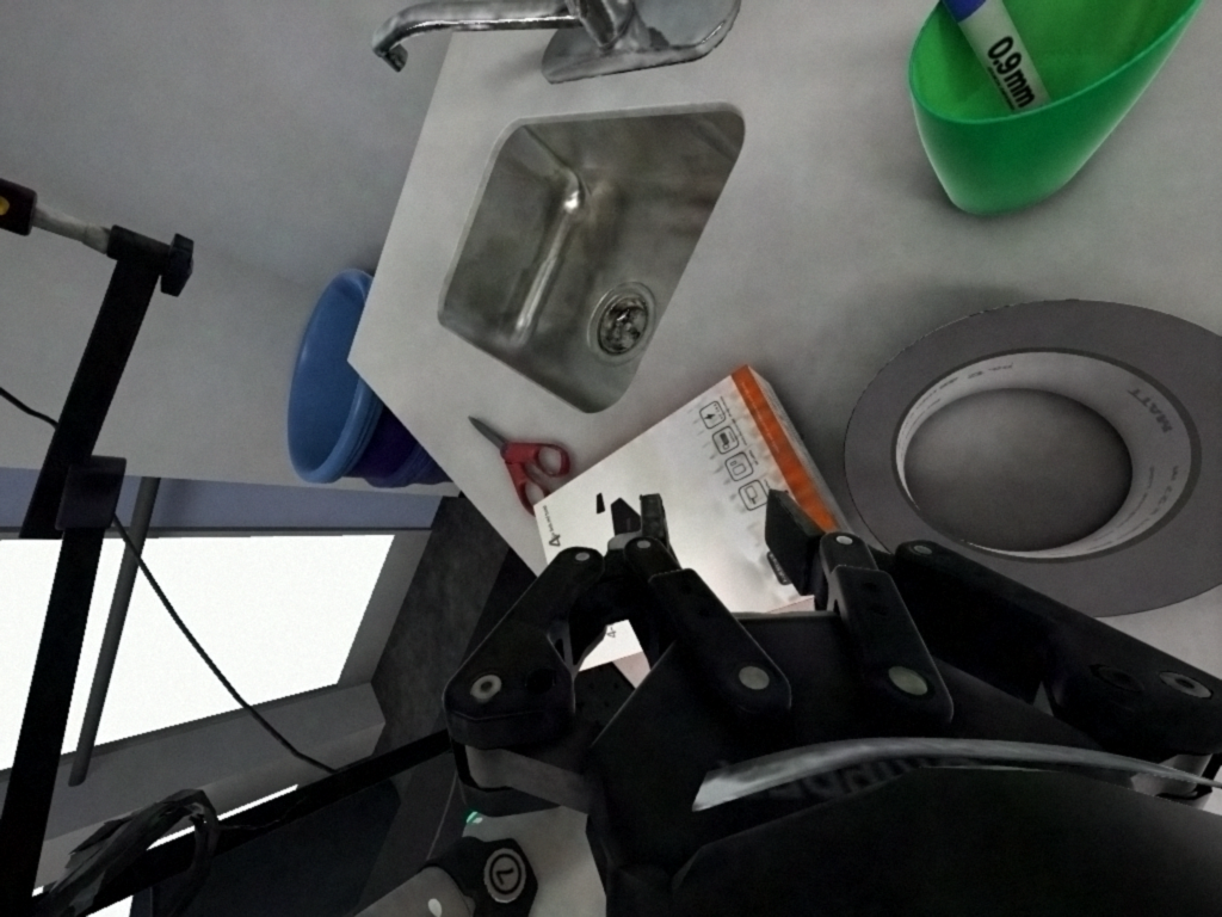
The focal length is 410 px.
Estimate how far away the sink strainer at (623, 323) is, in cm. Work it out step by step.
Actual size ≈ 8.0 cm
Opposite edges: (609, 352), (637, 297)
Size in pixels = √((637 − 609)² + (352 − 297)²) = 62 px
Depth = focal length × actual size ÷ size in pixels = 410 × 8.0 ÷ 62 = 52.9 cm
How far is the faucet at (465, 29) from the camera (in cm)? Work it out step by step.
Actual size ≈ 25.0 cm
Opposite edges: (371, 41), (631, 10)
Size in pixels = √((631 − 371)² + (41 − 10)²) = 262 px
Depth = focal length × actual size ÷ size in pixels = 410 × 25.0 ÷ 262 = 39.1 cm
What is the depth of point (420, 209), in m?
0.643
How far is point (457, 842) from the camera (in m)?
0.356
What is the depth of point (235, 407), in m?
1.159
